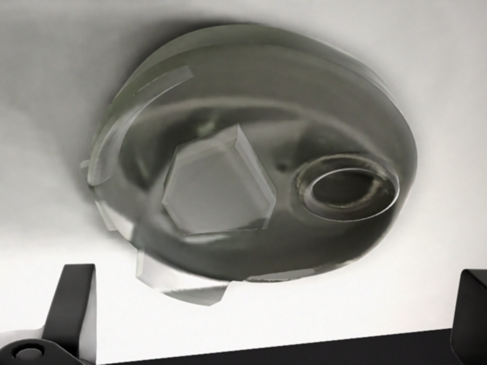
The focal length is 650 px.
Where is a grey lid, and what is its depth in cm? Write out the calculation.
Pixel: (302, 128)
Opposite edges: (104, 222), (391, 92)
Apparent size = √((391 - 104)² + (222 - 92)²) = 315 px
True size ≈ 8.7 cm
Depth = focal length · true size / apparent size = 650 · 8.7 / 315 = 18.0 cm
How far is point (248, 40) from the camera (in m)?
0.158
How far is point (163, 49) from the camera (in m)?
0.170
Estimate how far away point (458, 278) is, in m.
0.215
